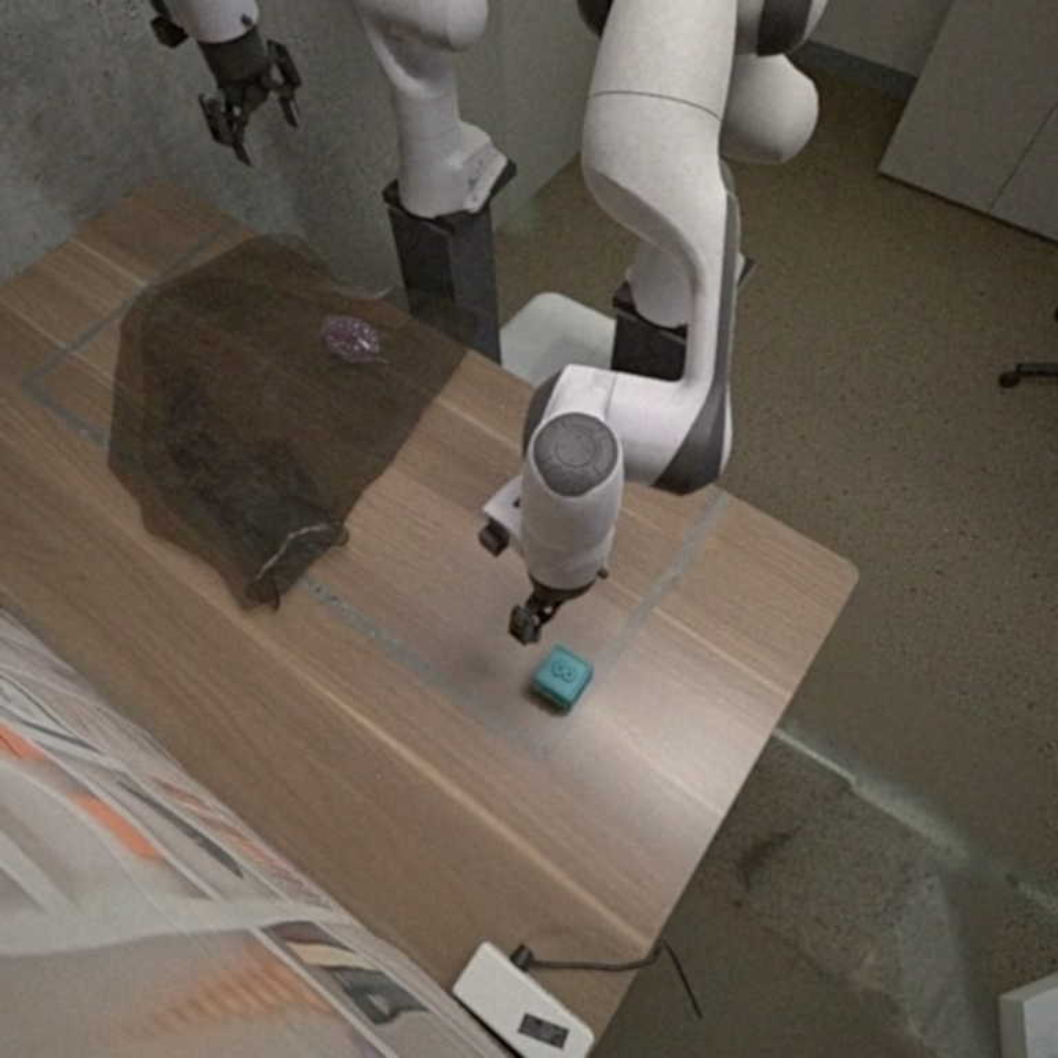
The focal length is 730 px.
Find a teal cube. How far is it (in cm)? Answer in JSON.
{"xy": [561, 672], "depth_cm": 89.4}
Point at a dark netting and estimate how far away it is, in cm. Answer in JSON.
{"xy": [284, 462], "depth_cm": 110.1}
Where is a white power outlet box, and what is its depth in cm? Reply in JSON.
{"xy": [526, 1027], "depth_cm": 73.1}
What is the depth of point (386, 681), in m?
0.95
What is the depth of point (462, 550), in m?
1.04
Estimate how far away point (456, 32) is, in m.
1.03
